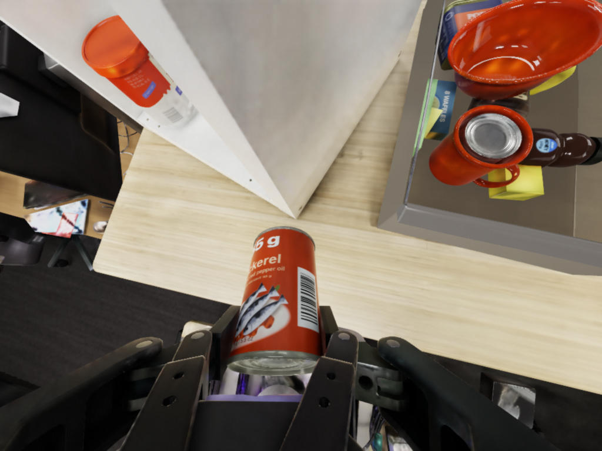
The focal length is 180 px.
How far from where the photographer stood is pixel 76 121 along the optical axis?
1.533ft

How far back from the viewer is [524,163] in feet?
0.898

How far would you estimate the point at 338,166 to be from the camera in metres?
0.342

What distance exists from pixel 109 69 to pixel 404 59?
0.492 meters

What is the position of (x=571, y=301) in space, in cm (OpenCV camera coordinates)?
(38.9, 10.9, 26.5)

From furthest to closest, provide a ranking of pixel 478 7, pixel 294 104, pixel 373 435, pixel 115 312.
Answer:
pixel 115 312 > pixel 373 435 > pixel 478 7 > pixel 294 104

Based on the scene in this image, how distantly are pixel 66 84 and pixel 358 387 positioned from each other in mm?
804

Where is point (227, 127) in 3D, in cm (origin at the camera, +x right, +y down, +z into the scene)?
(-4.4, -5.9, 11.1)

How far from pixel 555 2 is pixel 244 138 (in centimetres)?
48.0

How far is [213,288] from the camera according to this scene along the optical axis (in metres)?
0.323

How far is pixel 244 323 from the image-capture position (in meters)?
0.099

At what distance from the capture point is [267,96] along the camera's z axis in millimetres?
107

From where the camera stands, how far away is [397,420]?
0.067 meters

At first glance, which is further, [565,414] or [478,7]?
[565,414]

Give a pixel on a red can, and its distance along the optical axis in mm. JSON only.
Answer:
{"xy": [288, 334], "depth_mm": 91}

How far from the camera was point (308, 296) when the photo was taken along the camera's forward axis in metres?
0.112

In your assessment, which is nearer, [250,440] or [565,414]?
[250,440]

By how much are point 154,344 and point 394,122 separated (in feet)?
1.423

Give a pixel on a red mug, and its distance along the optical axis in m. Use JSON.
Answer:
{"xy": [448, 168], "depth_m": 0.278}
